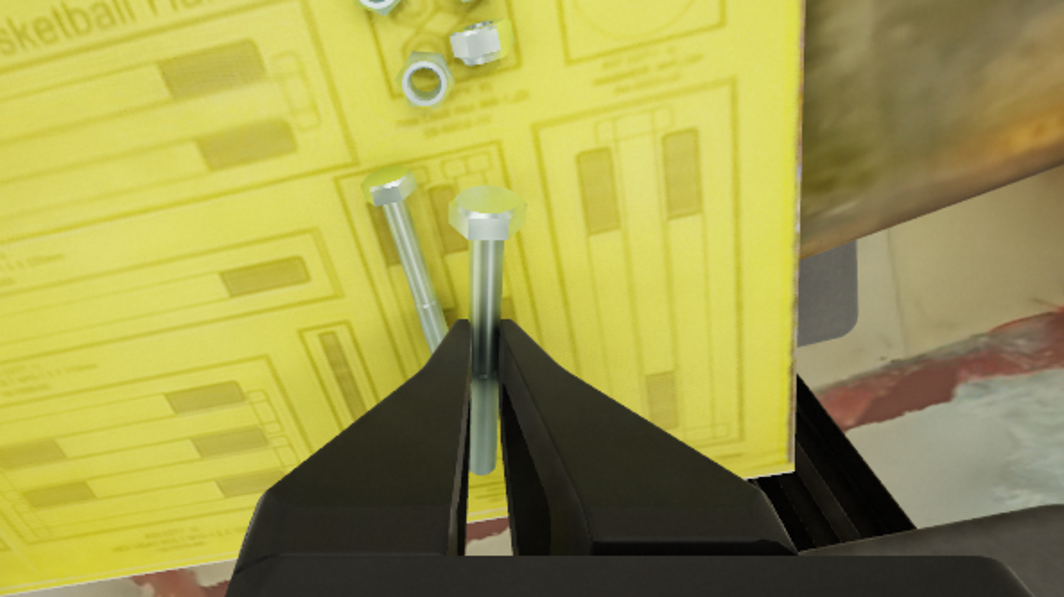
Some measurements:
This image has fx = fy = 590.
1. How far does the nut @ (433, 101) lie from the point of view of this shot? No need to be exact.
roughly 15 centimetres
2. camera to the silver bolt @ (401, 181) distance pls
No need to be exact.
roughly 16 centimetres
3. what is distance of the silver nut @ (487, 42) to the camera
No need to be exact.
roughly 14 centimetres
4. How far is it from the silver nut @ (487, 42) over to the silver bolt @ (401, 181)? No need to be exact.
roughly 4 centimetres
